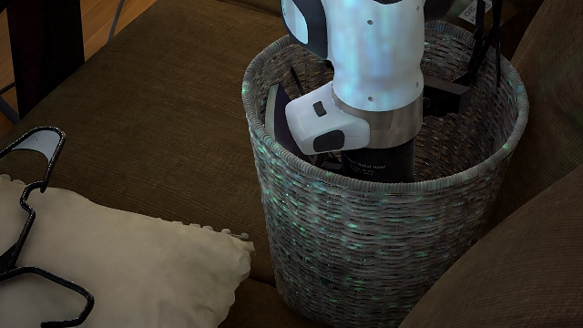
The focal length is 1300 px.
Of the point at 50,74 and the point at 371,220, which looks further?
the point at 50,74

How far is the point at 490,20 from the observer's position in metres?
1.783

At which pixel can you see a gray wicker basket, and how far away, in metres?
(281, 170), 1.230 metres

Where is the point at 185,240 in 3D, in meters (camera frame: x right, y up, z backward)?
(-0.109, -0.079, -1.340)

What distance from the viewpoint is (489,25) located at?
179.3 cm

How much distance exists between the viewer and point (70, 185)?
61.61 inches

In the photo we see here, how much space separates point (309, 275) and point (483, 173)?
0.711 ft

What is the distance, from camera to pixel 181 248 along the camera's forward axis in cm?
132.5

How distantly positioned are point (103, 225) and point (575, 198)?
51.9 cm

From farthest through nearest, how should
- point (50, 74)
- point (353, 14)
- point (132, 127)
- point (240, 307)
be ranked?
point (50, 74) > point (132, 127) > point (240, 307) > point (353, 14)

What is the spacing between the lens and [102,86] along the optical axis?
170.8 centimetres

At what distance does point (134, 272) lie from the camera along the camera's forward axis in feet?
4.124

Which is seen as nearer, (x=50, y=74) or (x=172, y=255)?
(x=172, y=255)

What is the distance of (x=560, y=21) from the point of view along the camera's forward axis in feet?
4.350

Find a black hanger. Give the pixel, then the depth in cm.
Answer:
(52, 148), 134.7 cm

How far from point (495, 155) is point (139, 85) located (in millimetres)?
634

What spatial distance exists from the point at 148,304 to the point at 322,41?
0.977 feet

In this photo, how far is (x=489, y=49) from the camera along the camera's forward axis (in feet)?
4.403

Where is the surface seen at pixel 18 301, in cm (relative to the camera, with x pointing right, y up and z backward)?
(-24.5, -12.3, -117.2)
